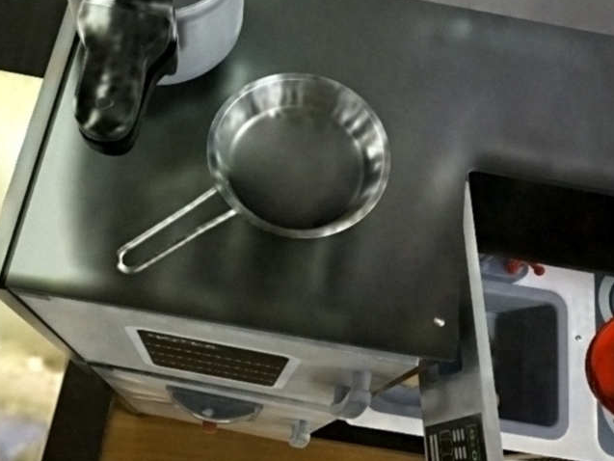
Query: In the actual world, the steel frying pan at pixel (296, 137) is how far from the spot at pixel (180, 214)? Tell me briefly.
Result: The distance is about 11.0 centimeters.
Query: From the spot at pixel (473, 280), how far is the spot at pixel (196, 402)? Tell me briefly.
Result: Looks like 39.1 centimeters.
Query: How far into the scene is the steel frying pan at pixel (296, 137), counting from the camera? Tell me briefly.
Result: That's 49.2 centimeters.
